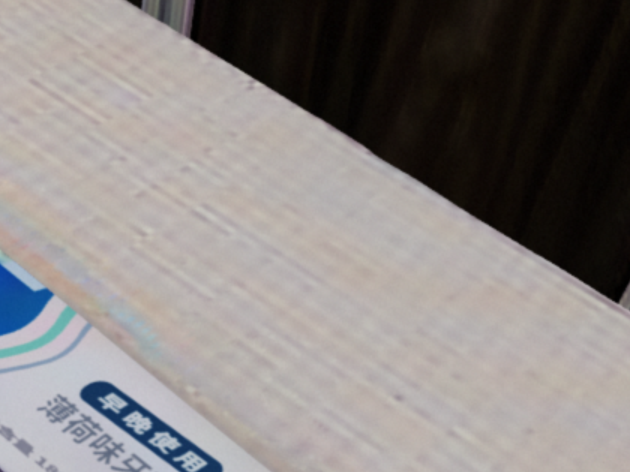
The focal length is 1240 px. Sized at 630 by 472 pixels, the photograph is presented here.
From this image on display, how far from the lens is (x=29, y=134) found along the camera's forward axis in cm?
54.2

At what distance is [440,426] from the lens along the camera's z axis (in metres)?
0.474

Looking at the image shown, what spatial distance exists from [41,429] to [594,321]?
0.789 feet

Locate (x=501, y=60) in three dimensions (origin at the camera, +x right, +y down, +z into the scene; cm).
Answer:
(18.0, -16.9, 118.0)

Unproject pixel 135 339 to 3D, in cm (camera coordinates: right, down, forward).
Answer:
(-6.8, 3.9, 47.7)

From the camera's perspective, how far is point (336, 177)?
55.7 cm

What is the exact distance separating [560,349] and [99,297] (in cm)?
18.8

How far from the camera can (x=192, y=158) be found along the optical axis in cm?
54.9

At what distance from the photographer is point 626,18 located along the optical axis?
3.677ft

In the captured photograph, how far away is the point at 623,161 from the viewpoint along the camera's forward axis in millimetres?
1237

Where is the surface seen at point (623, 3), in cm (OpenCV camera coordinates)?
(27.9, -21.0, 110.7)

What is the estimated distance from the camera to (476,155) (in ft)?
4.175

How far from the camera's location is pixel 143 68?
1.917ft

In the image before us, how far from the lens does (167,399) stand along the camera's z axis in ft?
1.385
